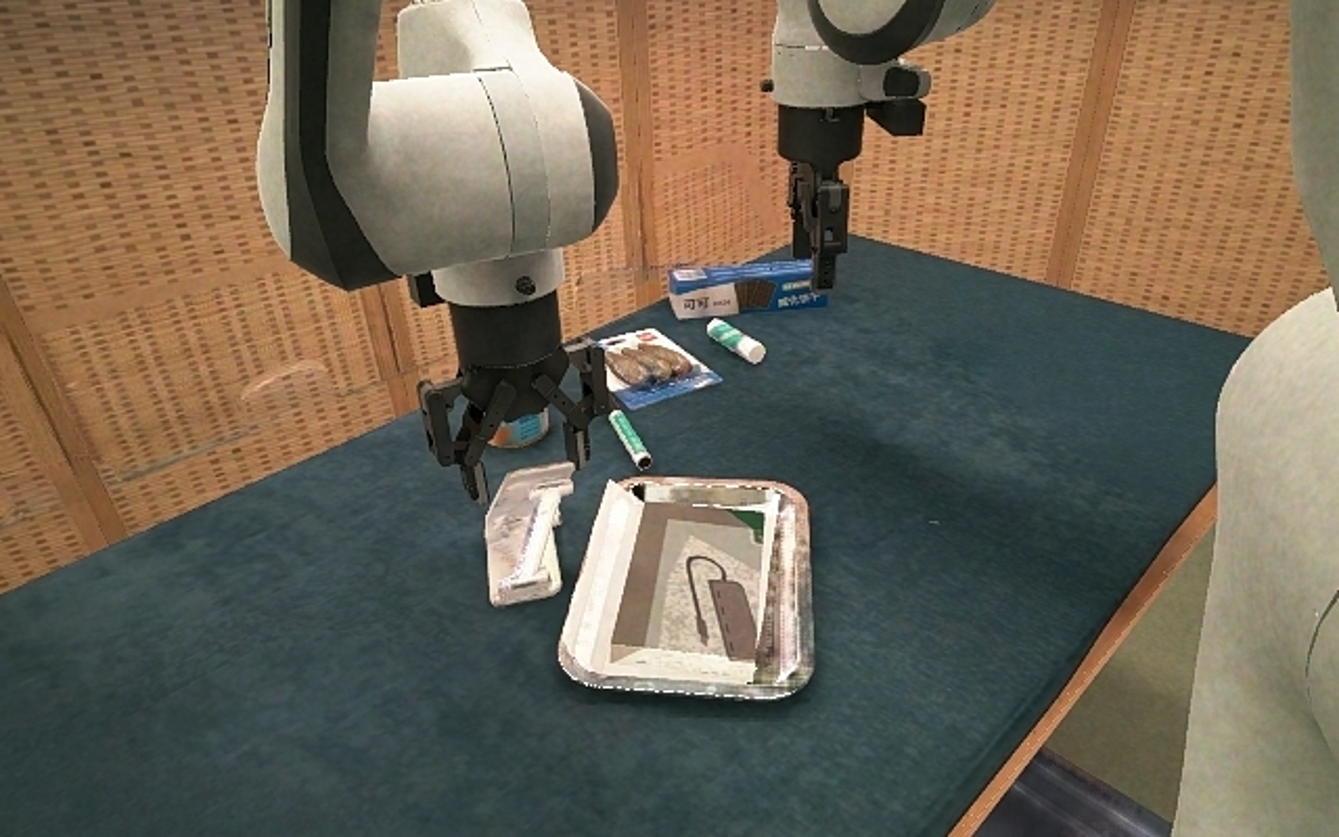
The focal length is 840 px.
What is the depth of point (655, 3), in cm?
143.2
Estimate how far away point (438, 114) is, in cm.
40.5
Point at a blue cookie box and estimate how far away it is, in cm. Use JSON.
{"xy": [701, 285], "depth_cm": 113.1}
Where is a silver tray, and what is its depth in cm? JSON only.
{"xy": [789, 609], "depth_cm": 65.6}
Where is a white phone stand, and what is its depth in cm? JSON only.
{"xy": [534, 494], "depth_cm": 65.3}
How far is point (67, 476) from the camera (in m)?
1.26
